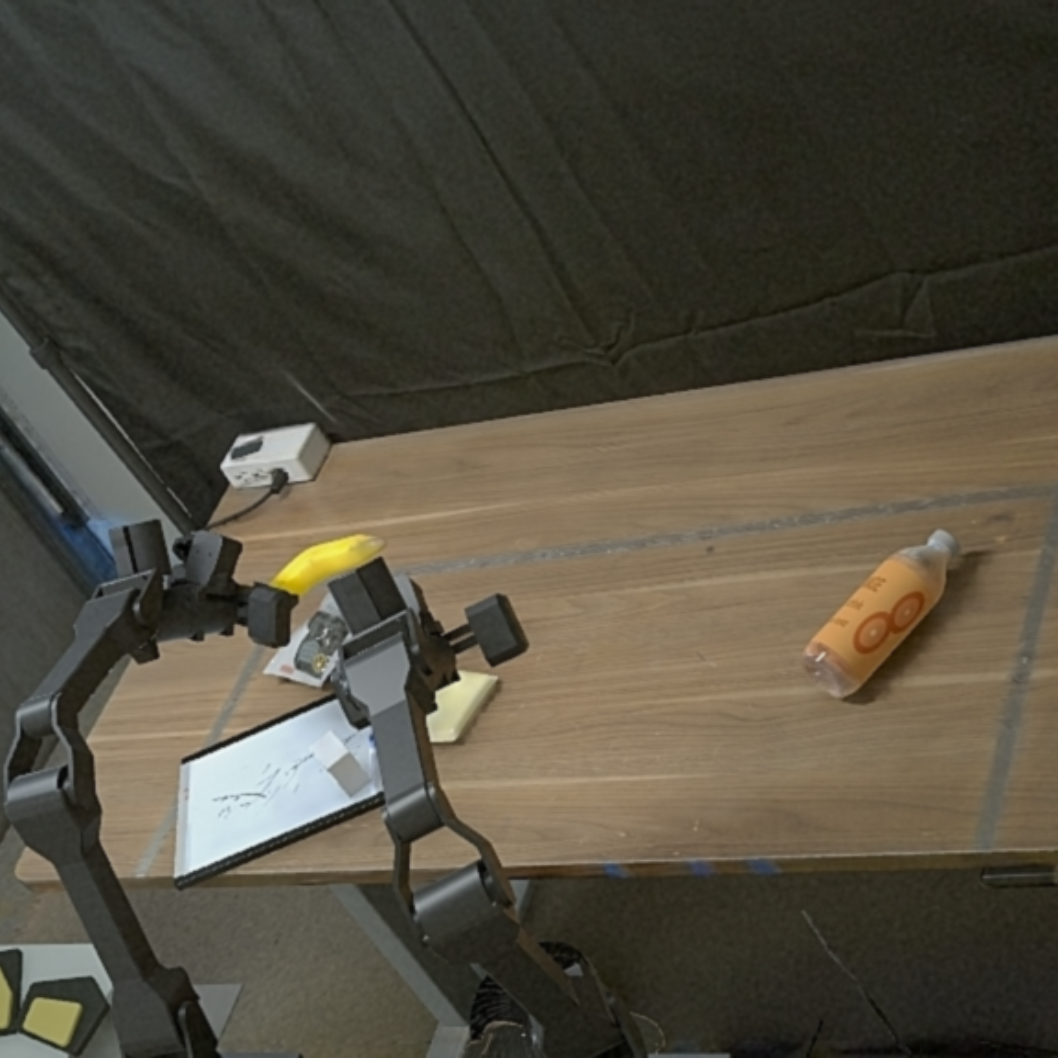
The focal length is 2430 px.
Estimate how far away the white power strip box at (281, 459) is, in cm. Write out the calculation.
Physical size ≈ 15.4 cm
Edge pixels: (220, 468), (330, 453)
Size in pixels = √((330 - 220)² + (468 - 453)²) = 111 px
Depth = focal length × physical size / size in pixels = 2430 × 15.4 / 111 = 337.1 cm
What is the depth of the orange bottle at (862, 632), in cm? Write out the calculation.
Physical size ≈ 19.9 cm
Edge pixels: (816, 684), (942, 545)
Size in pixels = √((942 - 816)² + (684 - 545)²) = 188 px
Depth = focal length × physical size / size in pixels = 2430 × 19.9 / 188 = 257.2 cm
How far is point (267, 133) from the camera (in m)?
2.919
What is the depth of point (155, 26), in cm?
284.2
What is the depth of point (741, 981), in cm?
347.6
